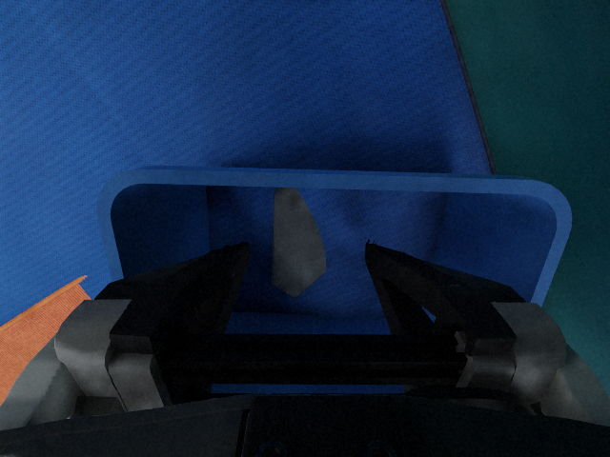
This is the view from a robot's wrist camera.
With depth held fixed, what translation aligns the gripper with pixel column 260, row 35, in millimetres? Answer: 23 mm left and 104 mm up, then it's aligned.
For a straight-on approach to pixel column 26, row 283, what lateral and vertical repositioning does the gripper need first, in millimetres? Answer: Move 205 mm left and 48 mm down.
Calculate the tool-frame translation, excluding approach, that aligns the gripper with pixel column 249, row 124. Give it in millimetres. Answer: Slide 33 mm left and 62 mm up.
Question for the scene: gripper goes 60 mm ahead in its facing direction — is pixel column 249, row 124 still beyond it? Answer: no
